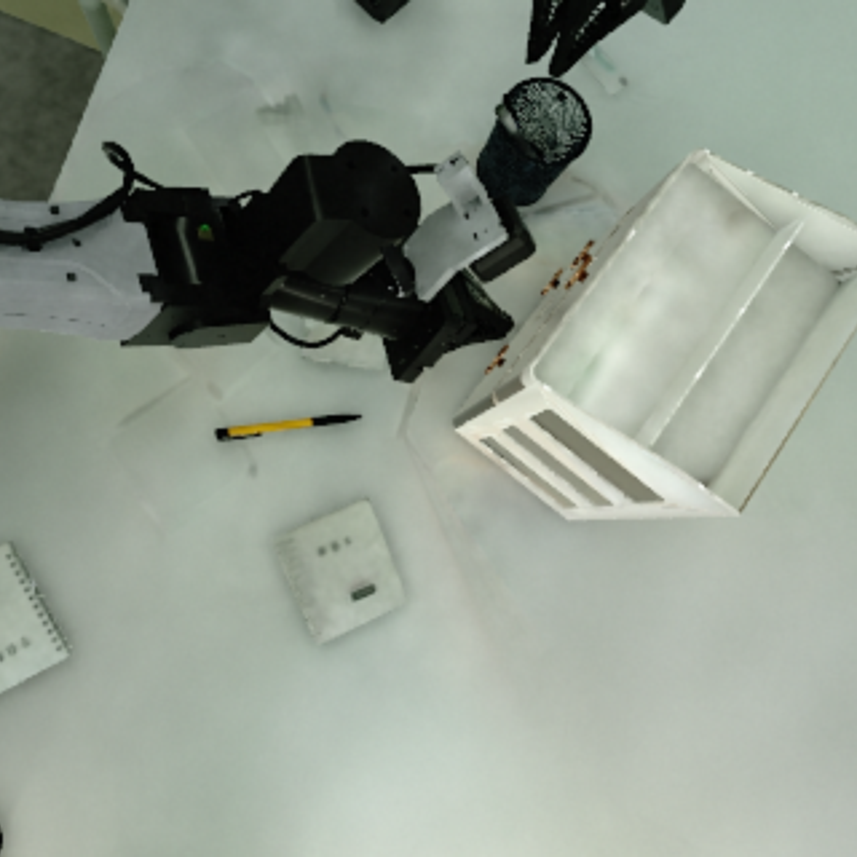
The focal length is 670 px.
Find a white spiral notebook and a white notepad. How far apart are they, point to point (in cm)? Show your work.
White spiral notebook: at (14, 625), depth ≈ 57.1 cm
White notepad: at (360, 587), depth ≈ 61.3 cm
Difference in the image plane ≈ 29.4 cm
Depth difference = 61.3 - 57.1 = 4.2 cm
Distance = sqrt(difference in the image plane^2 + depth difference^2) = sqrt(29.4^2 + 4.2^2) = 29.7 cm
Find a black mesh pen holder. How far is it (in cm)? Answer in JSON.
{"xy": [502, 172], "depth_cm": 64.9}
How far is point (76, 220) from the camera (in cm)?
31.1
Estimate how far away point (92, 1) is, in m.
0.768
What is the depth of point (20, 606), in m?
0.574
